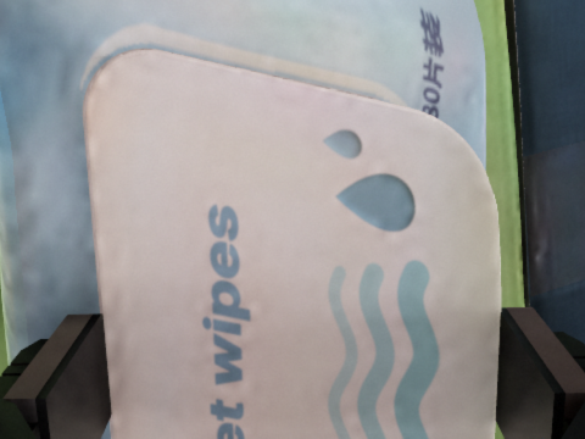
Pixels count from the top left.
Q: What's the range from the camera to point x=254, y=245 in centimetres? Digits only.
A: 13.9
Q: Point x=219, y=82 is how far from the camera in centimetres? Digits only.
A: 13.2
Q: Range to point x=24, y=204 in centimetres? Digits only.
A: 13.9
